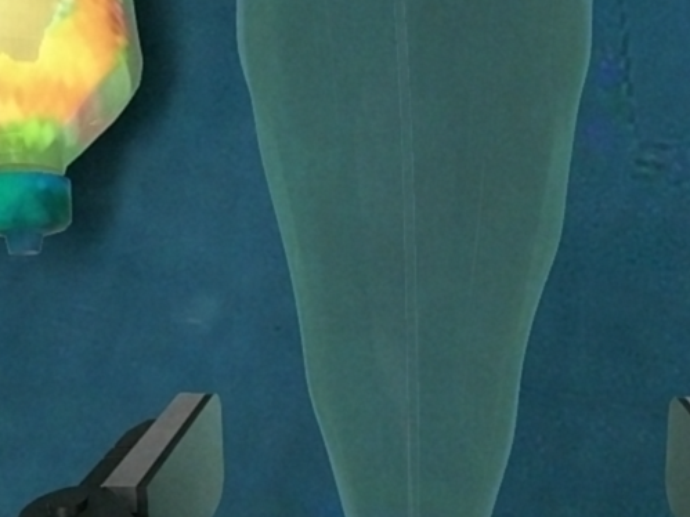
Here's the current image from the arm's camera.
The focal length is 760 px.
(1) Need the farther of point (72, 21) and the green spray bottle at (415, 55) from the camera.
Solution: point (72, 21)
(2) how far behind point (162, 430), depth-wise, is point (29, 169)?
Solution: approximately 3.9 inches
(3) Looking at this photo, what's the depth of point (3, 137)?
Solution: approximately 8.6 inches
(4) What is the distance between the camera and point (90, 32)?
Solution: approximately 8.5 inches
(5) depth from camera for point (109, 38)
Solution: approximately 8.7 inches
